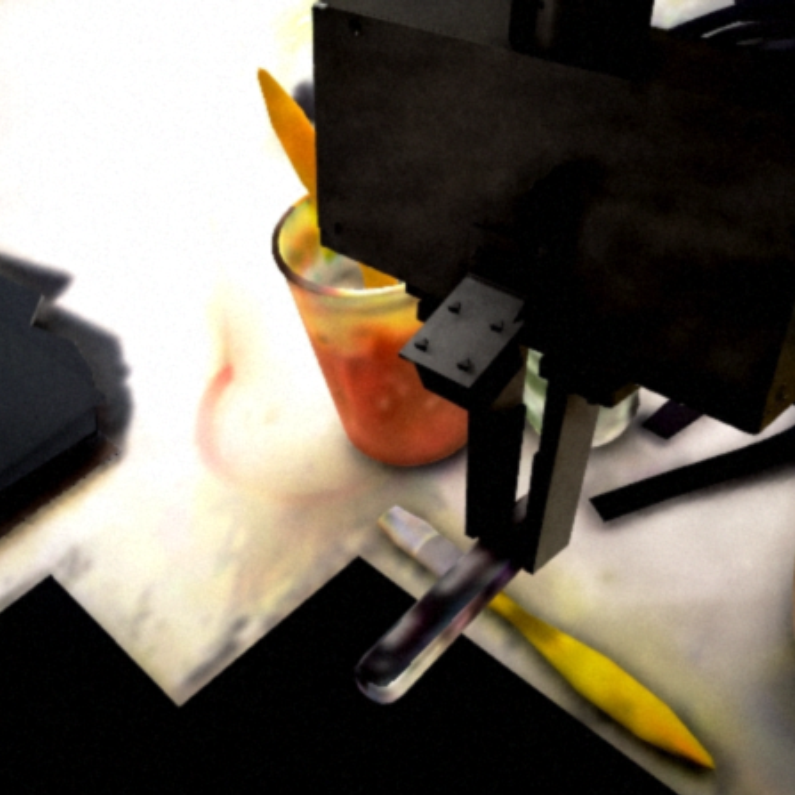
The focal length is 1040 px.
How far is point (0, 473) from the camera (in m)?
0.640
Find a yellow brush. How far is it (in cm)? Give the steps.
Pixel: (650, 728)
Edge pixels: (590, 700), (617, 667)
Size in pixels = sqrt((617 - 590)^2 + (700 - 667)^2) = 43 px
Physical size ≈ 2.1 cm
Distance from the camera = focal length * physical size / size in pixels = 1040 * 2.1 / 43 = 50.8 cm
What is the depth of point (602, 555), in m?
0.547
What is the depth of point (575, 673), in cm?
49.1
